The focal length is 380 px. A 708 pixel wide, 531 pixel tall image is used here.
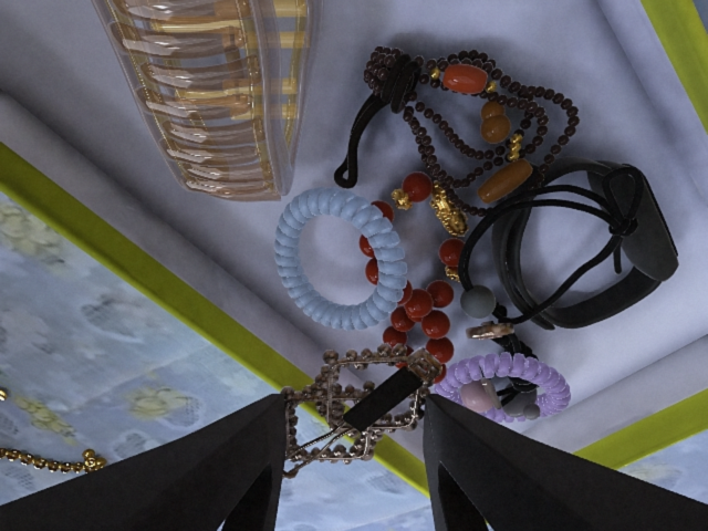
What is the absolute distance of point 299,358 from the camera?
159mm

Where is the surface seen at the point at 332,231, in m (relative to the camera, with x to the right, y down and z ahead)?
(-0.008, -0.013, 0.148)

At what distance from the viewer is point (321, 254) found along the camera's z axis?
0.500 feet

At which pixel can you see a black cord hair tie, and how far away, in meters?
(475, 298), 0.136 meters

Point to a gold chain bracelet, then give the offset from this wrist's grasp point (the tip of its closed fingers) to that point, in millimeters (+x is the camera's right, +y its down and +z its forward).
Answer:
[86,455], offset (-146, 69, 124)

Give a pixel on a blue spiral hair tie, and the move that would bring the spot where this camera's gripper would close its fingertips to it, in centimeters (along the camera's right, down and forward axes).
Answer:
[358,320], offset (0.2, -1.5, 4.8)

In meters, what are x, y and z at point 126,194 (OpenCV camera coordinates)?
(-0.083, -0.026, 0.140)

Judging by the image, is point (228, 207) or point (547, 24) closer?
point (547, 24)

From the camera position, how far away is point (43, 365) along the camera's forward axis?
0.598ft

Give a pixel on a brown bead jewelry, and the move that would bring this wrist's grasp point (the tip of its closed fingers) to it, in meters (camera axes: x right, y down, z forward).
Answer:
(385, 69), offset (0.009, -0.090, 0.024)

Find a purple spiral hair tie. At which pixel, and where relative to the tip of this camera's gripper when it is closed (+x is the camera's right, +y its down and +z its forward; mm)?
(556, 401), offset (83, 21, 72)

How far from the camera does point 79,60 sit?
12.1 cm

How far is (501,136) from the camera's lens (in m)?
0.114

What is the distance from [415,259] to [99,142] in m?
0.121

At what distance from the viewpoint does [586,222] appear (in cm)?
14.5

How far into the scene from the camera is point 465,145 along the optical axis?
0.396ft

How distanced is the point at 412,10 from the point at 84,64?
104 mm

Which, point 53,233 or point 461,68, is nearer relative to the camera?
point 461,68

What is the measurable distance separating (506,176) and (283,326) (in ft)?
0.340

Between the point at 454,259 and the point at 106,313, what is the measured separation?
0.149 m

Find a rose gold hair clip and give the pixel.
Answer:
[388, 395]

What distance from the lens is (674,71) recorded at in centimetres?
10.3

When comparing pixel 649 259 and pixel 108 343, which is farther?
pixel 108 343
